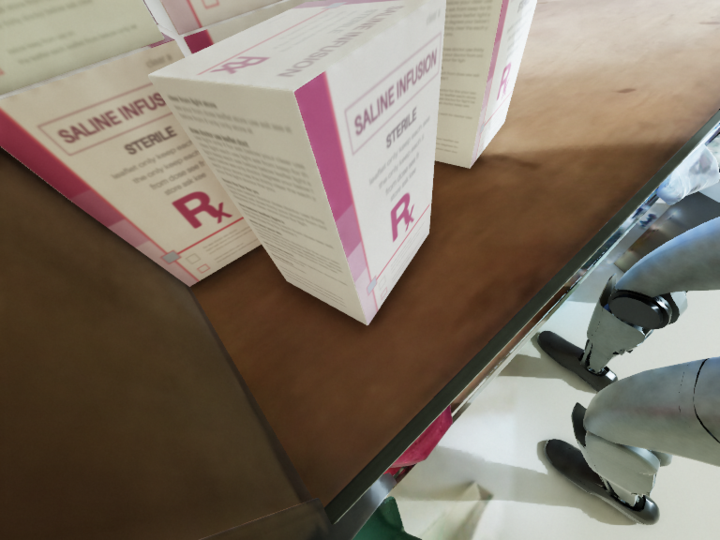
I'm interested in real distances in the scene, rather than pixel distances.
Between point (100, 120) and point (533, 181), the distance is 10 inches.
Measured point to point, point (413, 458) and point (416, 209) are 15 inches apart.
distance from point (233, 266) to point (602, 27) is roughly 20 inches
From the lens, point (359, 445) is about 4 inches away.
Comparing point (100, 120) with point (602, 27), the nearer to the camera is point (100, 120).
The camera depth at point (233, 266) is 7 inches.
